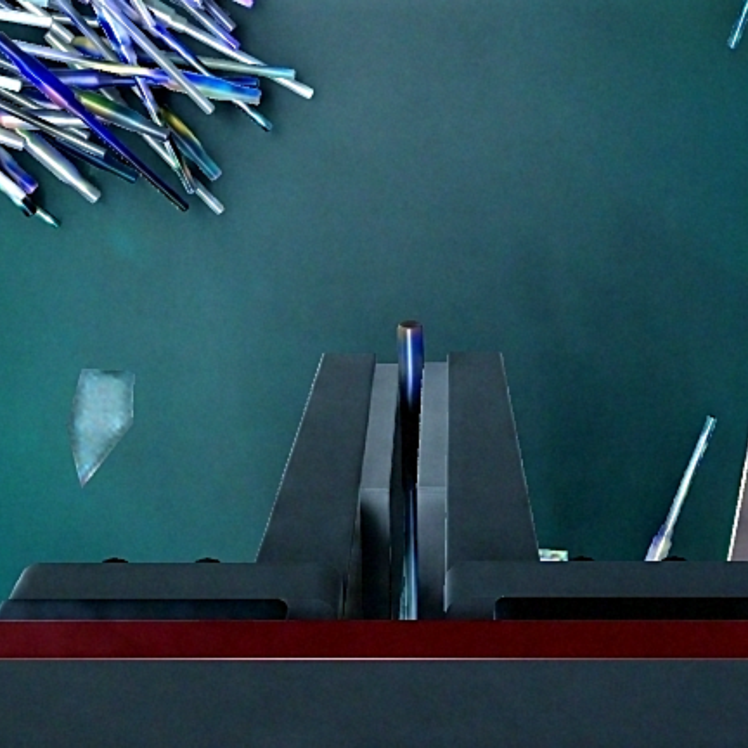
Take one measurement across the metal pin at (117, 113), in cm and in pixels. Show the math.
True size ≈ 2.1 cm
Endpoints: (74, 94), (169, 137)
Apparent size = √((169 − 74)² + (137 − 94)²) = 104 px
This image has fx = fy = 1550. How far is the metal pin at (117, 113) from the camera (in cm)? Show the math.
Depth = focal length × true size ÷ apparent size = 1550 × 2.1 ÷ 104 = 31.3 cm
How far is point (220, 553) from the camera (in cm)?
36.8
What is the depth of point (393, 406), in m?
0.18
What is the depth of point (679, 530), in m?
0.36
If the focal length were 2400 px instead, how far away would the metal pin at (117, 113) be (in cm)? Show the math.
Depth = focal length × true size ÷ apparent size = 2400 × 2.1 ÷ 104 = 48.5 cm
